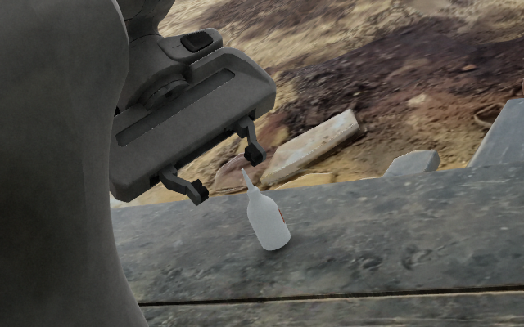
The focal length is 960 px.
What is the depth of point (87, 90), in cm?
45.1
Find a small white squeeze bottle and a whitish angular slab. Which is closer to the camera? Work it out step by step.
Small white squeeze bottle: at (259, 204), depth ≈ 91.5 cm
Whitish angular slab: at (305, 144), depth ≈ 135.9 cm
Depths: 91.5 < 135.9
Closer to the camera: small white squeeze bottle
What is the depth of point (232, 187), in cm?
135.3
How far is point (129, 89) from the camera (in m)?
0.954
